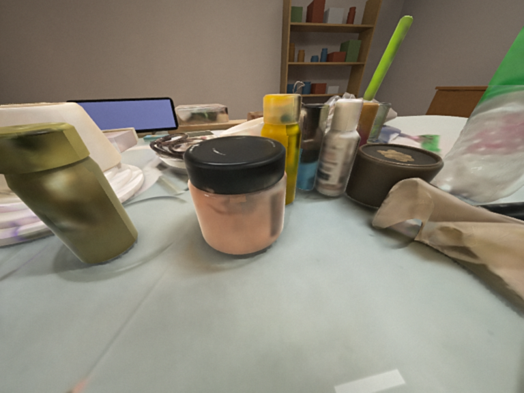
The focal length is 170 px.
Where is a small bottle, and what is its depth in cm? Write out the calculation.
Pixel: (340, 153)
Endpoints: (325, 194), (344, 130)
Size in pixels = √((344 − 325)² + (194 − 130)²) = 67 px
True size ≈ 6.8 cm
Depth = focal length × true size ÷ size in pixels = 170 × 6.8 ÷ 67 = 17.3 cm
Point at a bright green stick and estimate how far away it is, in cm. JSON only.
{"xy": [389, 56], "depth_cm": 18.8}
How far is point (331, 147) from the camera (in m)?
0.162
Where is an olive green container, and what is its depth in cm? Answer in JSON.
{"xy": [80, 195], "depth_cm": 9.7}
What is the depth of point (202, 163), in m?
0.089
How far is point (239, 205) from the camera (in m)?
0.096
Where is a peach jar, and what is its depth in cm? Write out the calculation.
Pixel: (235, 235)
Endpoints: (197, 218), (284, 210)
Size in pixels = √((284 − 197)² + (218 − 210)²) = 87 px
True size ≈ 6.1 cm
Depth = focal length × true size ÷ size in pixels = 170 × 6.1 ÷ 87 = 11.9 cm
